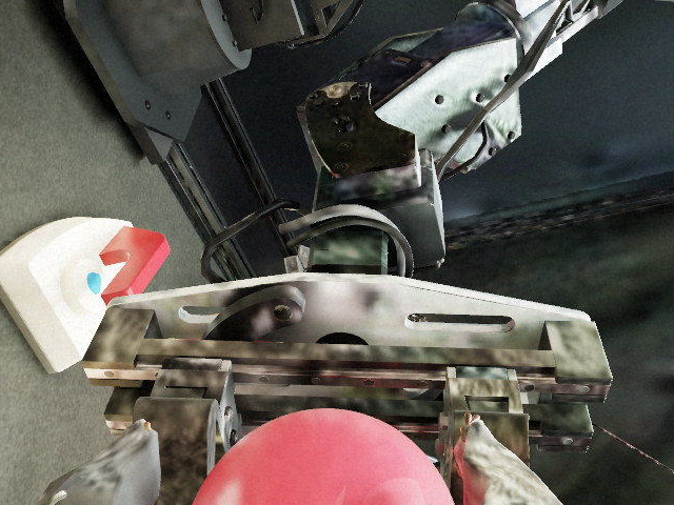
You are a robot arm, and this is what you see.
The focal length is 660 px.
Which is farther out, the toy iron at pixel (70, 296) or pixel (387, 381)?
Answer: the toy iron at pixel (70, 296)
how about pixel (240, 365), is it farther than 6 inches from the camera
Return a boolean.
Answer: true
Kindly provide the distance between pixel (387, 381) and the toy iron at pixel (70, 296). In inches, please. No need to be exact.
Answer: approx. 11 inches
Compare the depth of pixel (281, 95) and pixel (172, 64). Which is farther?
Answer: pixel (281, 95)
